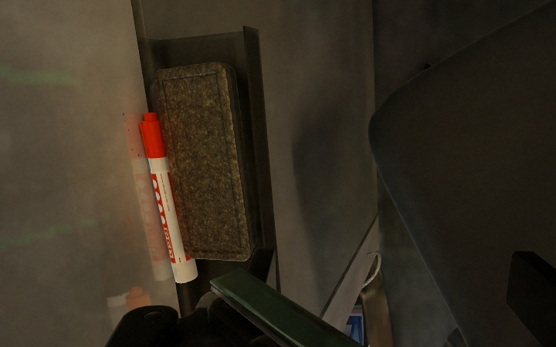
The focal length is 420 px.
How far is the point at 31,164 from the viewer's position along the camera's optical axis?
21.6 centimetres

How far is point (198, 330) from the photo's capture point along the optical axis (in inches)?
4.21

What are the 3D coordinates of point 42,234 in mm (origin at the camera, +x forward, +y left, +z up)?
(220, 118, -31)

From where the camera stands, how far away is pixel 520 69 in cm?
34.7

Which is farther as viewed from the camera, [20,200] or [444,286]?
[444,286]

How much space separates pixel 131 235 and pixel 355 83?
713 mm

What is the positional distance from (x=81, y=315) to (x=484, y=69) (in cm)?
35.4

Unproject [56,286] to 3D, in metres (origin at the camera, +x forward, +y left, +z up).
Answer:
(0.227, 0.115, -0.060)

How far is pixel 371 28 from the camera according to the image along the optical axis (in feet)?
3.497

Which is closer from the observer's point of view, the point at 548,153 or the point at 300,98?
the point at 548,153

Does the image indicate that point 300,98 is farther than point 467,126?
Yes

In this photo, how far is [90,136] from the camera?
0.250m

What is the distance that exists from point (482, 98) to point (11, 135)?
33.9cm

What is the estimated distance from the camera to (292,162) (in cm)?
54.8

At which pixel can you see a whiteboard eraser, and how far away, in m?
(214,131), 0.265 m

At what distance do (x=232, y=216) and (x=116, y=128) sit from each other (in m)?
0.089

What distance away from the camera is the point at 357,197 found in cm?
92.1

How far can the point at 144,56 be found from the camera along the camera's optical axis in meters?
0.291
